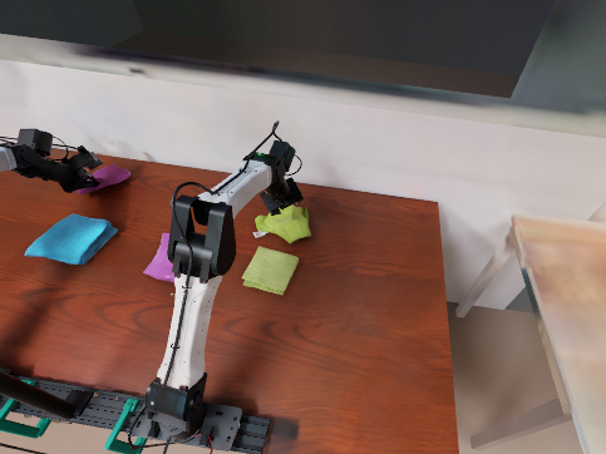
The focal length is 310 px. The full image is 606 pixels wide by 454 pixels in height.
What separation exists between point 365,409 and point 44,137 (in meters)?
1.125

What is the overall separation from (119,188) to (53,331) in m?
0.505

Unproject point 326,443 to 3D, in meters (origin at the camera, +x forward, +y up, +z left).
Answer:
(0.682, -0.445, -0.062)

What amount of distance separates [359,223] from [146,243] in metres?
0.662

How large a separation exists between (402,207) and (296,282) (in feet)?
1.523

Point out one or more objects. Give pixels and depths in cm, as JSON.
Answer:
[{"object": "purple cloth", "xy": [107, 173], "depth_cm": 124.2}, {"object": "blue cloth", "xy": [74, 238], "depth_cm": 100.6}, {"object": "folded green cloth", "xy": [262, 266], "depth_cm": 94.0}]

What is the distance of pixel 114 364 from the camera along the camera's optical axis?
2.728ft

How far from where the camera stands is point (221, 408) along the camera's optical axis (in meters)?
0.705

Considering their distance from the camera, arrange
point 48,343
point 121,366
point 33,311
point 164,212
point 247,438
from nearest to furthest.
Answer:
point 247,438
point 121,366
point 48,343
point 33,311
point 164,212

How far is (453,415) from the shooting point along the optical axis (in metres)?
0.678

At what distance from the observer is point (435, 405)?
694 mm

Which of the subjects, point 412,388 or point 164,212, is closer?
point 412,388

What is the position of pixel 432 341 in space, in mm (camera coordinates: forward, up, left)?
(780, -297, -343)

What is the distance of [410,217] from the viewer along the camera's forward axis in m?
1.046

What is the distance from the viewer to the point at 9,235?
1.109 m

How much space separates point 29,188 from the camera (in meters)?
1.241

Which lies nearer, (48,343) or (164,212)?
(48,343)

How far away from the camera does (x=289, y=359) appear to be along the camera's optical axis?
0.794 metres
